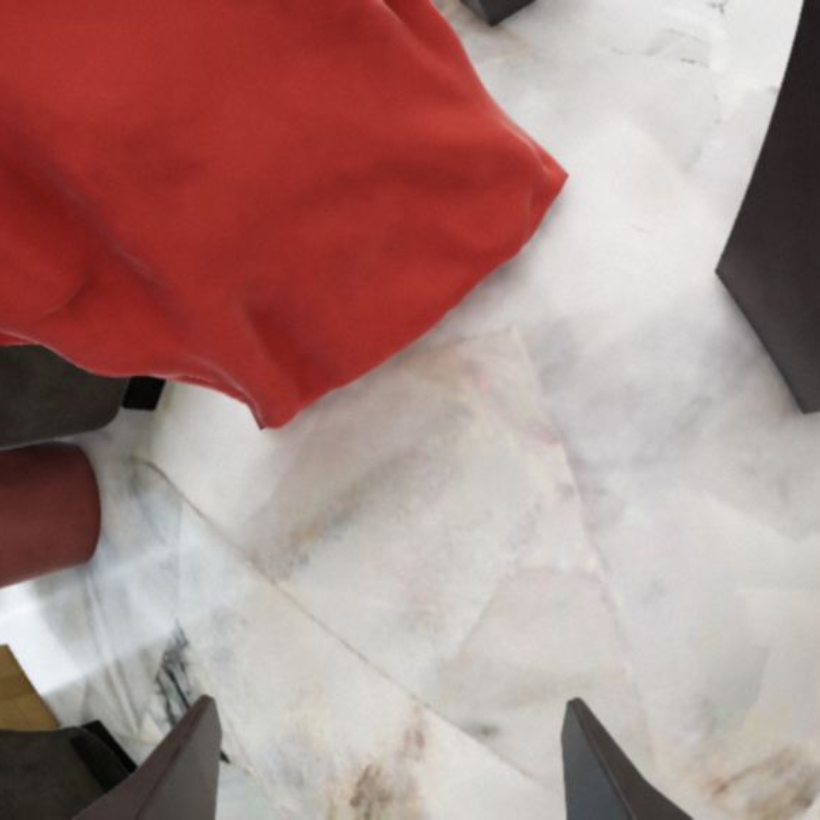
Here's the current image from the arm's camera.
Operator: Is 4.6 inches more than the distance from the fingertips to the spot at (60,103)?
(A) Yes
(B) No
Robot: (B)
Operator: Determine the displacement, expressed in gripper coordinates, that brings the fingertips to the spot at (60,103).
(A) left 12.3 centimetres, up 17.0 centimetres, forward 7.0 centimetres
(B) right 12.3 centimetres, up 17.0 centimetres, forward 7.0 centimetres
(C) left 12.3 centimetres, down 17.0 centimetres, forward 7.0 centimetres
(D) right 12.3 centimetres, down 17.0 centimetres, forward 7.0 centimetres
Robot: (A)
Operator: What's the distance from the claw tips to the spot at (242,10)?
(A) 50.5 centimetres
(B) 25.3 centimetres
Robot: (B)
